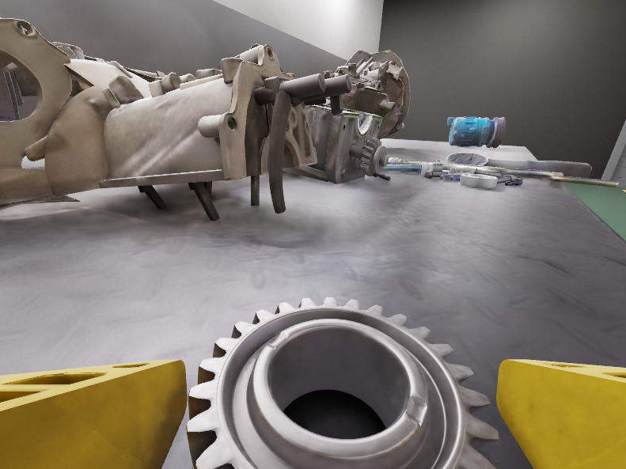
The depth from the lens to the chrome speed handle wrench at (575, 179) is 0.532 m.
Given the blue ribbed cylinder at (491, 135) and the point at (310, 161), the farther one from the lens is the blue ribbed cylinder at (491, 135).
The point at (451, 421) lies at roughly 0.060 m from the camera.
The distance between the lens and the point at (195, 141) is 0.217 m.
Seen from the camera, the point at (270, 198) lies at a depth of 0.351 m.
